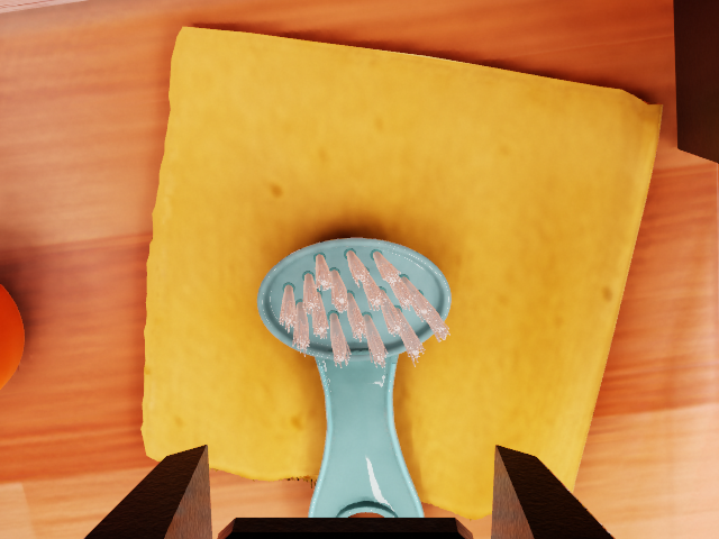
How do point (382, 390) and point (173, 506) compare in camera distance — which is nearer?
point (173, 506)

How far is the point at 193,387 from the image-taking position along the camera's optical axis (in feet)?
0.662

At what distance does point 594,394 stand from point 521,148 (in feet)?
0.211

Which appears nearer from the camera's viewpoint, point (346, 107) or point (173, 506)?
point (173, 506)

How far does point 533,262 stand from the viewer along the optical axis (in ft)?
0.621

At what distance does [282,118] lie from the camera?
0.599 feet

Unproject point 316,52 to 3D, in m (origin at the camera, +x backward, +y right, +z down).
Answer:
(-0.179, -0.010, -0.048)

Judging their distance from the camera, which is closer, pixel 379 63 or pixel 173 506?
pixel 173 506

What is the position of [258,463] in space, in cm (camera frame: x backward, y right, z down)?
(-20.5, -2.6, 4.9)

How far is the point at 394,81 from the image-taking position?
0.592 feet

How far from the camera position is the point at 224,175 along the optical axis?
0.613ft

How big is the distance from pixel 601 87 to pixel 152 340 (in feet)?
0.399

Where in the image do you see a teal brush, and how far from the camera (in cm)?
(315,299), 15.8 cm

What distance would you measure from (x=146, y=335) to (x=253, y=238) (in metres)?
0.037

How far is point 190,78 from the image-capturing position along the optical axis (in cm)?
18.1

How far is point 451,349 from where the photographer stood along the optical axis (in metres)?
0.196

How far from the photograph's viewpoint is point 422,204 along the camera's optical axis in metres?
0.188

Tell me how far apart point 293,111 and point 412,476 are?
0.097m
